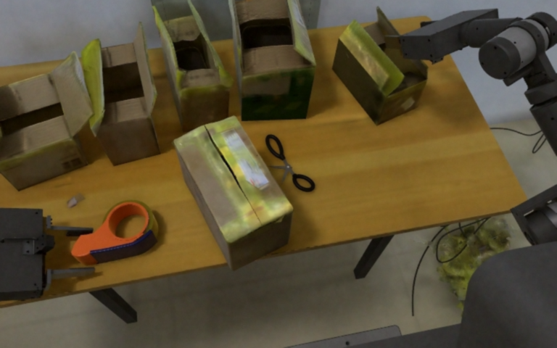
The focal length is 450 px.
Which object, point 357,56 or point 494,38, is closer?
point 494,38

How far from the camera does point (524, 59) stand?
636 millimetres

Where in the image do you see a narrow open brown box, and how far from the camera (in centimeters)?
(211, 88), 94.2 centimeters

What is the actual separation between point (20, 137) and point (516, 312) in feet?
3.158

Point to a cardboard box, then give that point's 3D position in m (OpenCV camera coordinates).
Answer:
(218,167), at (-0.106, -0.011, 0.800)

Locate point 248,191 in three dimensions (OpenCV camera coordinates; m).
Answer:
(-0.052, 0.029, 0.780)

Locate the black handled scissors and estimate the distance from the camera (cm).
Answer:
[273, 137], 102.0 cm

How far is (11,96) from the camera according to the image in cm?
93.8

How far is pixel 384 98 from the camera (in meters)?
0.981

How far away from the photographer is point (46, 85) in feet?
3.132

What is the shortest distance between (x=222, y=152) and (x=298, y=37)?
0.279 meters

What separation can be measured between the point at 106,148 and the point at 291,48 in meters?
0.433

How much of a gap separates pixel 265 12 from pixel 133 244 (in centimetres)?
56.6

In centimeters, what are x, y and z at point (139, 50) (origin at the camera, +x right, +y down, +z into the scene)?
(-28.4, -25.3, 92.4)

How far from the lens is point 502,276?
0.150m

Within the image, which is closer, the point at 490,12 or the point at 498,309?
the point at 498,309

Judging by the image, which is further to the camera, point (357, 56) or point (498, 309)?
point (357, 56)

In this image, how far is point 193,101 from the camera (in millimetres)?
955

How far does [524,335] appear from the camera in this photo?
0.136m

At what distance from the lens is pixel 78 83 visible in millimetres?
906
